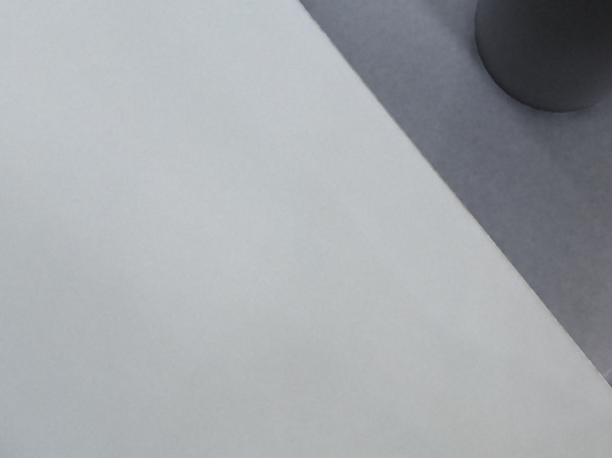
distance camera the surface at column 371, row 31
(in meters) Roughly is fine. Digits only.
0.79
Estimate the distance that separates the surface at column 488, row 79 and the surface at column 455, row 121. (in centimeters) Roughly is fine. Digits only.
4
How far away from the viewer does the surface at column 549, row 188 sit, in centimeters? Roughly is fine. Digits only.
78
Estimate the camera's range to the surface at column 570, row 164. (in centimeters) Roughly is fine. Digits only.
78
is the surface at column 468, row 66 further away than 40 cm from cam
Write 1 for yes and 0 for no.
1
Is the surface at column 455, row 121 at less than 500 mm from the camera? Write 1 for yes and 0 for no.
0
